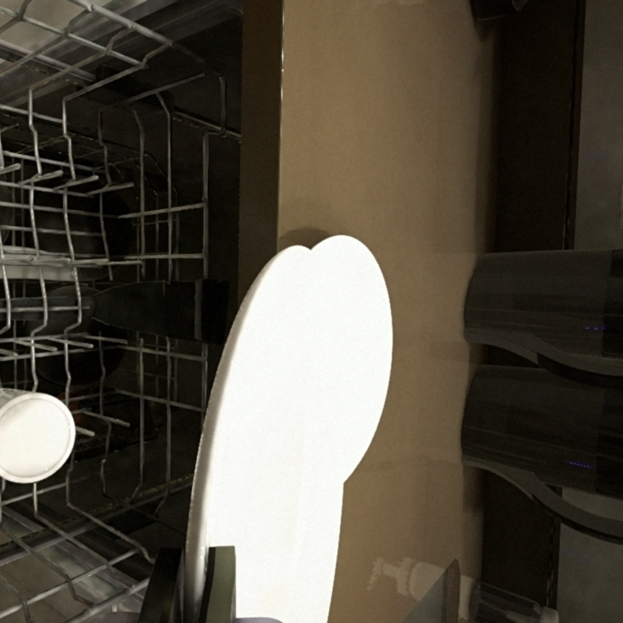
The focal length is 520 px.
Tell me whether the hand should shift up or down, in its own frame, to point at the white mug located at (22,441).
down
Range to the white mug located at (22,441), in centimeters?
47.4 centimeters
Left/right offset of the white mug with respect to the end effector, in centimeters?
18.4 centimeters to the left
